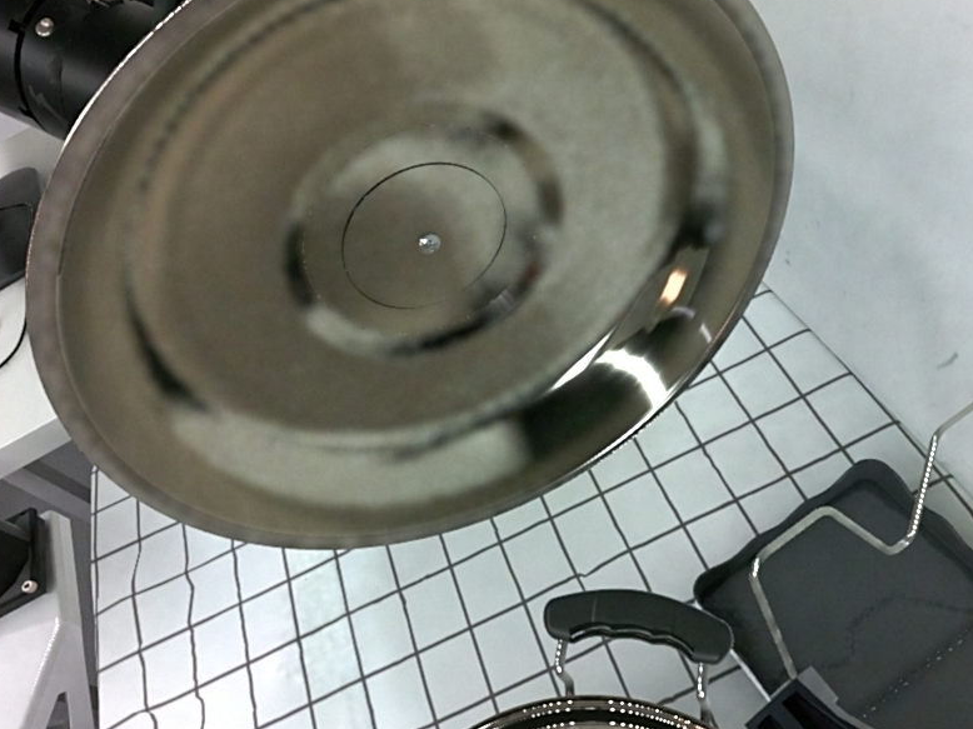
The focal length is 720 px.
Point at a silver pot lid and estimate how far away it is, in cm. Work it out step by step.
Position in the image: (329, 230)
Edge pixels: (28, 245), (776, 245)
Apparent size = 776 − 28 = 748 px
Actual size ≈ 21.0 cm
Distance from the camera = focal length × actual size ÷ apparent size = 720 × 21.0 ÷ 748 = 20.2 cm
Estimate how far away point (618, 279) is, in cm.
27.6
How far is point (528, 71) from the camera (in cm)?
20.2
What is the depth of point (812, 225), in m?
0.457
